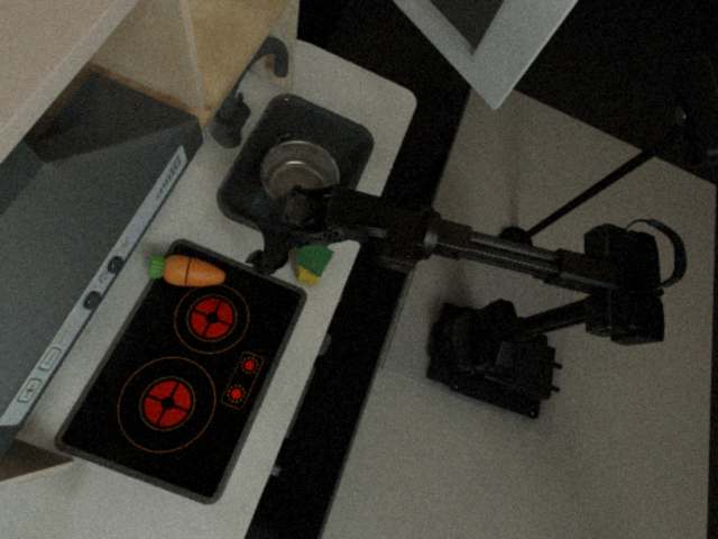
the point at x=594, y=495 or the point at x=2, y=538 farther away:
point at x=594, y=495
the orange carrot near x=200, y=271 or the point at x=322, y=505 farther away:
point at x=322, y=505
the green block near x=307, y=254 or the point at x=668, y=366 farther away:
point at x=668, y=366
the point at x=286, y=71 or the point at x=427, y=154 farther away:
point at x=427, y=154
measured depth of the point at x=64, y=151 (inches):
10.0
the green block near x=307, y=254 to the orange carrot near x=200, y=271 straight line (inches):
5.4
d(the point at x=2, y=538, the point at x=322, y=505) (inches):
27.3
